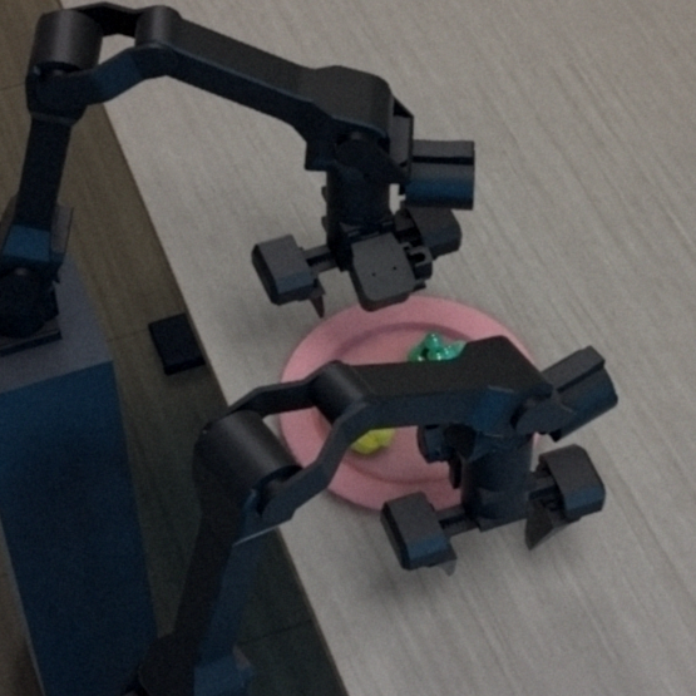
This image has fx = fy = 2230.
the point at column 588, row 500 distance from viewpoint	6.2 ft
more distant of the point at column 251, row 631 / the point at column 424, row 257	the point at column 251, row 631
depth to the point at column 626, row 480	6.7 ft
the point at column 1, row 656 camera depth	8.8 ft
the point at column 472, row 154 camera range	6.3 ft
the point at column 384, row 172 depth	6.2 ft
